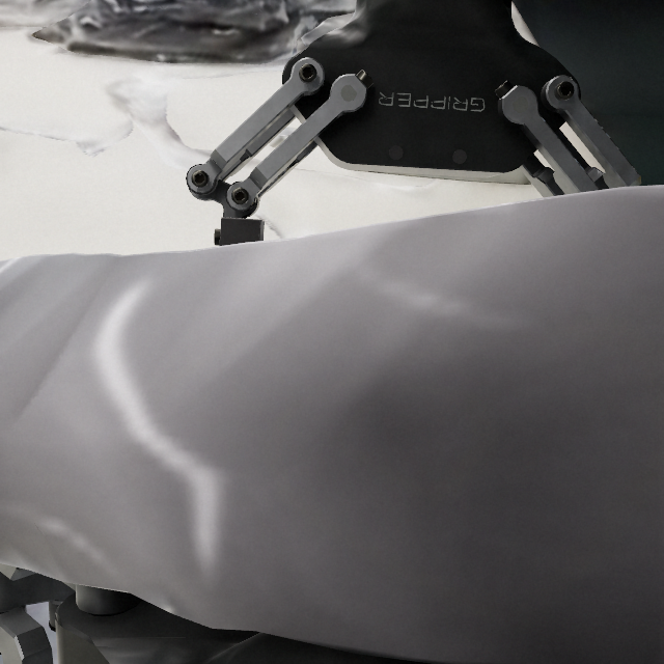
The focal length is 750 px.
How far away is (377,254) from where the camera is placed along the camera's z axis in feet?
0.243

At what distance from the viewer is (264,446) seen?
74mm

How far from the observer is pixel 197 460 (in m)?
0.077

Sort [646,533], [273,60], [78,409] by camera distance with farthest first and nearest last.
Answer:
1. [273,60]
2. [78,409]
3. [646,533]

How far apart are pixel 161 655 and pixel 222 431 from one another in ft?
0.142

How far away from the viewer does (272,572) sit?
0.075 metres

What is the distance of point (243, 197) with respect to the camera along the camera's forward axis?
23.4 cm

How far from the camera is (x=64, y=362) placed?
95mm

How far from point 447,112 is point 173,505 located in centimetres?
18.3

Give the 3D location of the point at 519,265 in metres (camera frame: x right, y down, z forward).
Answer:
(0.017, -0.006, 0.067)

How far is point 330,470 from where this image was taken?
0.070m

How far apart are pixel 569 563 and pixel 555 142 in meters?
0.188

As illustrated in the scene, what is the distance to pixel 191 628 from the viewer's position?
0.107 m

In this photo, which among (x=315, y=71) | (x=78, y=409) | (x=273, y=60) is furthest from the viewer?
(x=273, y=60)

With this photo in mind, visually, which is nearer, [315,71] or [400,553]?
[400,553]

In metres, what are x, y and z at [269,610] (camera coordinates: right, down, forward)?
(-0.006, 0.028, 0.077)

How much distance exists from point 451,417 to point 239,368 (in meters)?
0.024

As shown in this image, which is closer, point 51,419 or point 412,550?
point 412,550

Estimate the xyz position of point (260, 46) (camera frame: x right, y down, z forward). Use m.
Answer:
(-0.125, -0.504, 1.329)

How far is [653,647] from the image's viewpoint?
0.210 ft

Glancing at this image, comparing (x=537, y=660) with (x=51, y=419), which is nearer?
(x=537, y=660)

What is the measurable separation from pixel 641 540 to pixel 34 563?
8.3 cm

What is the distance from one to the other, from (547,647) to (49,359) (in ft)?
0.231
